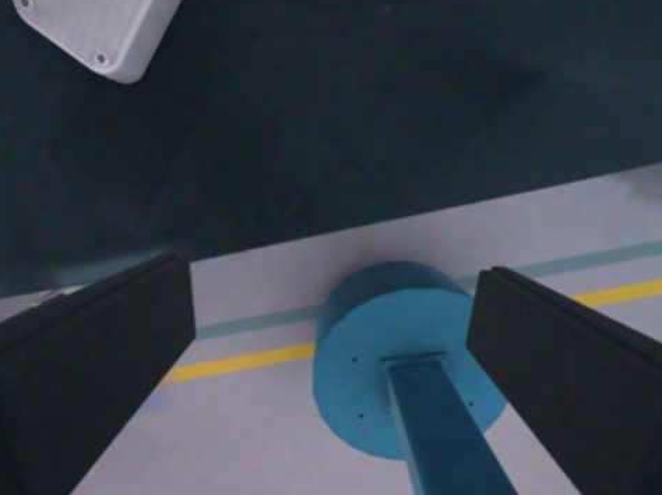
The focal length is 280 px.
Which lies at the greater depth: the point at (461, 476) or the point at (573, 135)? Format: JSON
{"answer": "point at (461, 476)"}

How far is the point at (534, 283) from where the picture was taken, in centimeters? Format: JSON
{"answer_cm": 6.1}

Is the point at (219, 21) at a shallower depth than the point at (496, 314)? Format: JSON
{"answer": false}

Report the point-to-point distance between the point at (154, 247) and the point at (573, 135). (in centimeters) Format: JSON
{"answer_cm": 29.2}

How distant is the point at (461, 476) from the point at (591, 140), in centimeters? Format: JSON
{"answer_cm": 53.1}

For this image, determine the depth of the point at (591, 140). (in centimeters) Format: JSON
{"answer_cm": 18.6}

